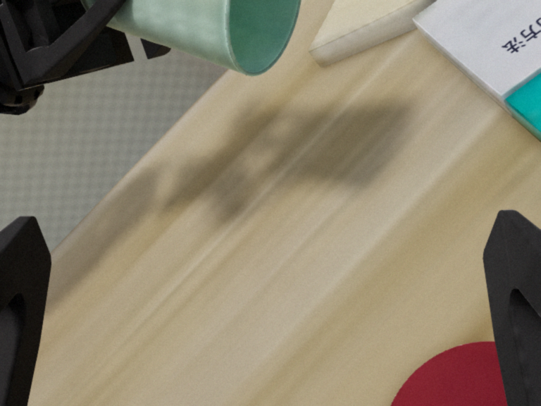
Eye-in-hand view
### In image terms, is pixel <467, 29> left of the end effector? Yes or no?
No

### Please report the distance between the fingertips and pixel <188, 35>. Answer in centimetres.
Approx. 22.1 centimeters

### Is pixel <466, 33> left or right of the gripper, and by how much, in centimetres?
Right 13.4 centimeters

